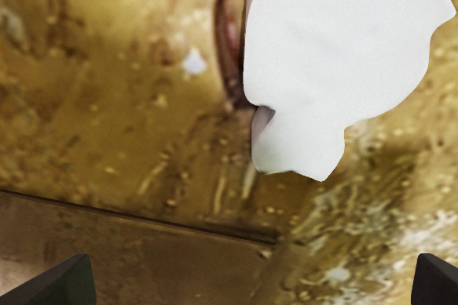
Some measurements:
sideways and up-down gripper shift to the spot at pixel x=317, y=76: 0.02 metres to the right, 0.04 metres up.
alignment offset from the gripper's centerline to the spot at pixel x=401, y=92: 0.04 metres to the right, 0.03 metres up.
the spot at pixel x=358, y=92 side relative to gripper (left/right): Right.
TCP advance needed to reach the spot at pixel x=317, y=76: 0.04 metres.
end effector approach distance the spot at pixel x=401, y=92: 0.04 metres.
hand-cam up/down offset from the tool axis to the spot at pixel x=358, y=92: 0.03 metres up.
